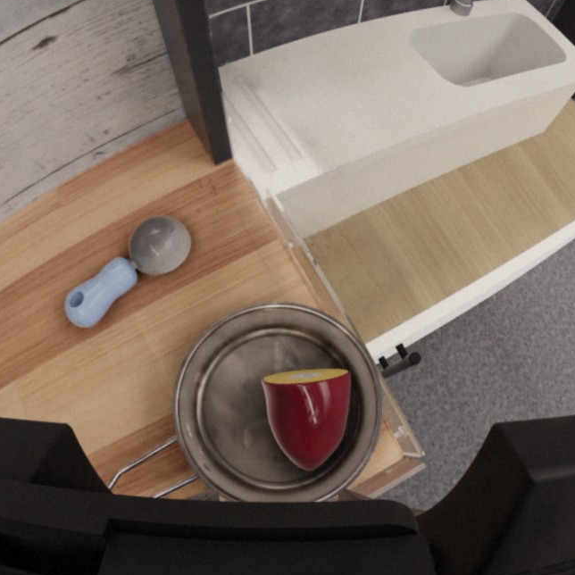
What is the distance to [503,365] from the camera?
2.711 feet

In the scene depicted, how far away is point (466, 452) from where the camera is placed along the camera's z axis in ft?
2.53

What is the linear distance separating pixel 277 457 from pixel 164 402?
0.218 ft

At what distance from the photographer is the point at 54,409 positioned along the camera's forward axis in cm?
21.4

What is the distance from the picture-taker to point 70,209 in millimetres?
254

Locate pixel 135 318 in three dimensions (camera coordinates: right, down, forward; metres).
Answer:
(-0.085, 0.016, 0.232)

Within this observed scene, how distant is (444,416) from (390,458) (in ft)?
2.16

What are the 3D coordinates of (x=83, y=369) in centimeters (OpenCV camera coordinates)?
(-11.5, 4.5, 22.2)

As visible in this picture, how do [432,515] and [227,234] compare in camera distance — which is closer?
[432,515]

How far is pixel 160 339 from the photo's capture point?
0.749 feet

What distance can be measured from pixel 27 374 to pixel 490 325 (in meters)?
0.86

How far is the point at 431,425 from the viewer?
78.7 centimetres

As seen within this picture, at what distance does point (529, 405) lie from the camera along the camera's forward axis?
2.624 feet

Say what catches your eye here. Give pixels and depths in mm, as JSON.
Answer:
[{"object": "dark red vegetable", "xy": [308, 425], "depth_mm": 180}, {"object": "scoop", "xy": [86, 304], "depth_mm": 213}]

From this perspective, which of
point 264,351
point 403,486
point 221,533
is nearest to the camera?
point 221,533

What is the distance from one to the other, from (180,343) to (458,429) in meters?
0.73

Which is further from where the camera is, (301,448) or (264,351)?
(264,351)

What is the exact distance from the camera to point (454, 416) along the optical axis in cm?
79.3
